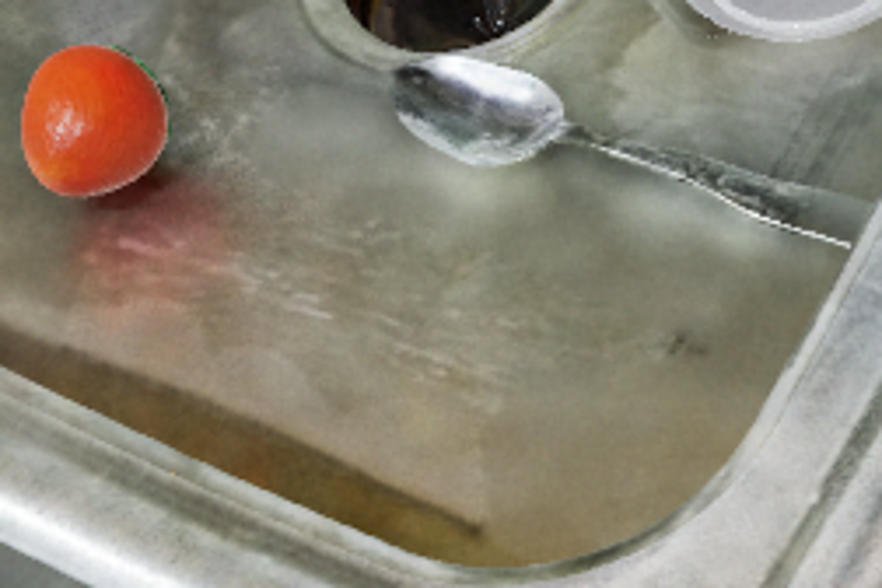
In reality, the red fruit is 4.3 cm wide.
